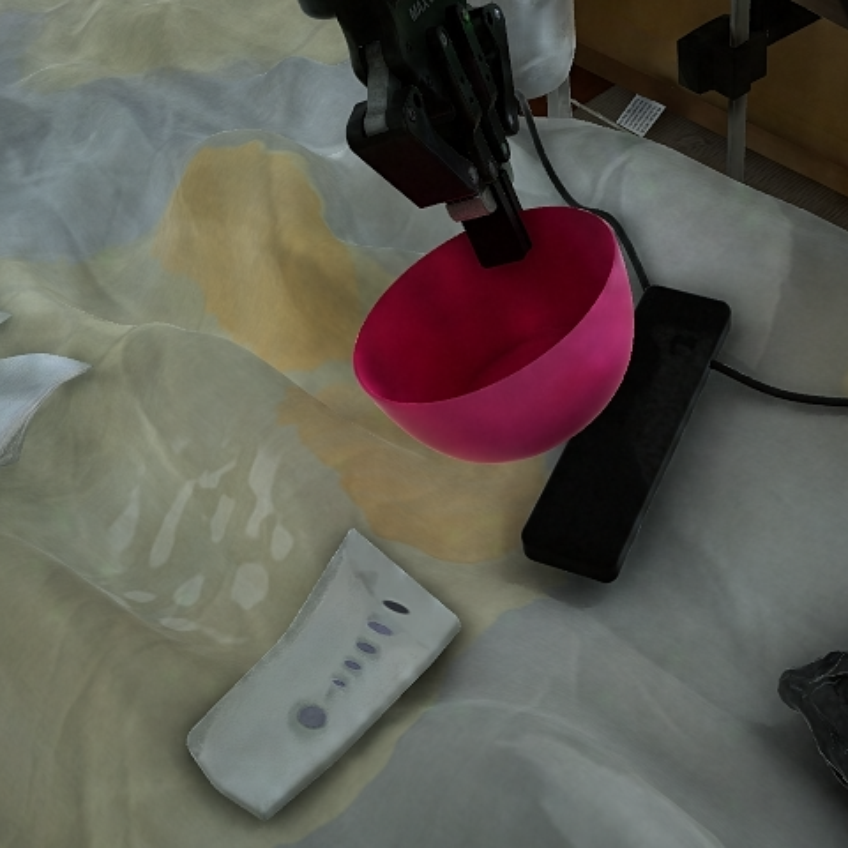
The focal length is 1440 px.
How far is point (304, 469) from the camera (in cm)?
66.4
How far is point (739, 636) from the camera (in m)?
0.603
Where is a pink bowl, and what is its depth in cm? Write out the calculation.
Pixel: (527, 334)
Endpoints: (367, 395), (630, 293)
Size in the image = sqrt((630 - 367)^2 + (395 - 293)^2) = 282 px
Actual size: about 11.6 cm
Depth = focal length * actual size / size in the image = 1440 * 11.6 / 282 = 59.2 cm
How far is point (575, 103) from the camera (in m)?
2.047
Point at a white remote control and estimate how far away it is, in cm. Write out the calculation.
Pixel: (331, 640)
Endpoints: (224, 796), (408, 575)
Size in the image = sqrt((408 - 224)^2 + (796 - 575)^2) = 288 px
Actual size: about 11.9 cm
Depth = focal length * actual size / size in the image = 1440 * 11.9 / 288 = 59.5 cm
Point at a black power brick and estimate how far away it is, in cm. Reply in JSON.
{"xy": [643, 421], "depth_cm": 66.4}
